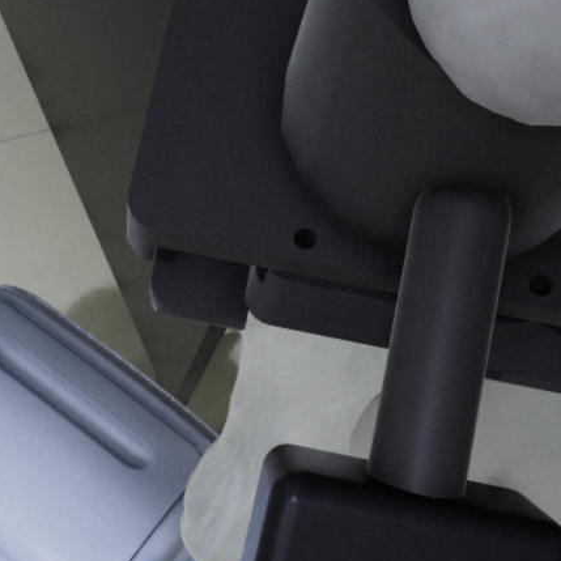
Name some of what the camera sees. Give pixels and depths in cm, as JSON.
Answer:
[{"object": "blue-grey bin", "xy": [39, 455], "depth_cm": 34.7}]

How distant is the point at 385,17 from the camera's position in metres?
0.124

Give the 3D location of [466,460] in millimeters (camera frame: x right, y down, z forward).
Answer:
(26, 26, 133)

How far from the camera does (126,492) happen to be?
13.87 inches

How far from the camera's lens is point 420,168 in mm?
140

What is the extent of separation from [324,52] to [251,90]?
0.103 ft

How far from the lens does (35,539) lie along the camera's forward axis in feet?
1.094

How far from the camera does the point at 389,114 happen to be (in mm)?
134

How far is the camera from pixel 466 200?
0.453 feet

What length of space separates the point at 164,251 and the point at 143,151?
0.098 feet

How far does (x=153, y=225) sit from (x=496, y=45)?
0.066 metres

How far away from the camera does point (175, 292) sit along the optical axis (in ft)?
0.602

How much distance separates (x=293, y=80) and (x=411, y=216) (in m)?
0.030

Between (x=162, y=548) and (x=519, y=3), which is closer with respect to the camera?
(x=519, y=3)

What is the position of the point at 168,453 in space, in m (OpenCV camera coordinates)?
(-0.048, 0.073, 0.386)

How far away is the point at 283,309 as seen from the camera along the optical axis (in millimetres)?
174
